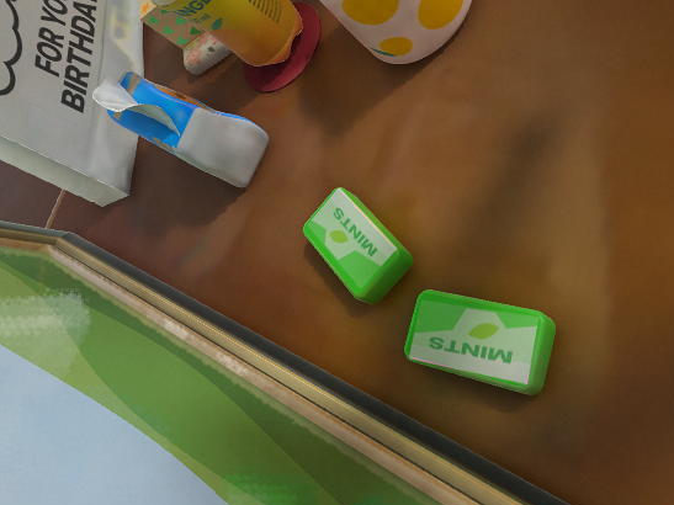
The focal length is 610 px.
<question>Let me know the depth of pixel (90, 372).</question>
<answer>Looking through the camera, pixel (90, 372) is about 13.5 in away.</answer>
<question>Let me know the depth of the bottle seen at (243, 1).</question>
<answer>Looking through the camera, the bottle seen at (243, 1) is about 19.2 in away.</answer>
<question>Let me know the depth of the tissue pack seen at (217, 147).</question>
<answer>Looking through the camera, the tissue pack seen at (217, 147) is about 19.4 in away.</answer>
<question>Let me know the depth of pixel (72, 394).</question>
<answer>Looking through the camera, pixel (72, 394) is about 12.1 in away.</answer>
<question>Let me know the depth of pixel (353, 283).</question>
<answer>Looking through the camera, pixel (353, 283) is about 16.4 in away.</answer>
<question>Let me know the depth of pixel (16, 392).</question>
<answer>Looking through the camera, pixel (16, 392) is about 11.4 in away.</answer>
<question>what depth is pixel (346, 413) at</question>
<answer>Pixel (346, 413) appears at a camera distance of 14.8 in.</answer>
